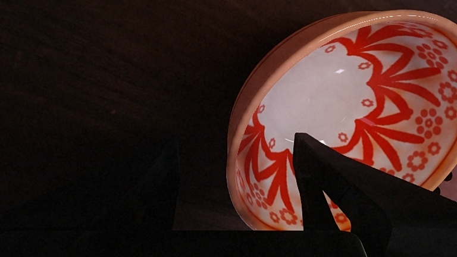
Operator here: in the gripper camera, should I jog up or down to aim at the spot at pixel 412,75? up
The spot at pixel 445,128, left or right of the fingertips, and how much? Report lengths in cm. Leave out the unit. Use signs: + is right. 9.9
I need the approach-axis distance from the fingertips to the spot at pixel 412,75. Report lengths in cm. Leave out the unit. 3.7
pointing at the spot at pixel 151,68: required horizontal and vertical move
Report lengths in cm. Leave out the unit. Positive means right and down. [-4.0, -2.2]
